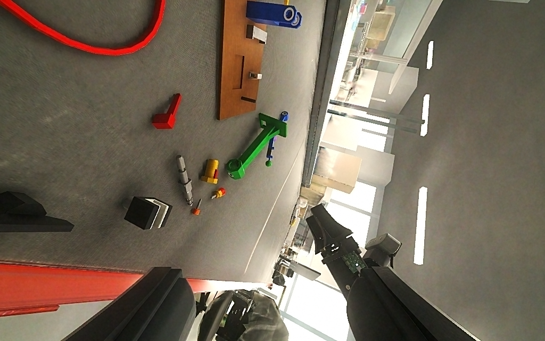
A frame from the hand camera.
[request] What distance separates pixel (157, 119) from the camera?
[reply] 21.3 centimeters
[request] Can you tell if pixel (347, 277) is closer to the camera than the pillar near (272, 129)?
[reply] Yes
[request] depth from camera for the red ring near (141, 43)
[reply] 17.4 centimeters
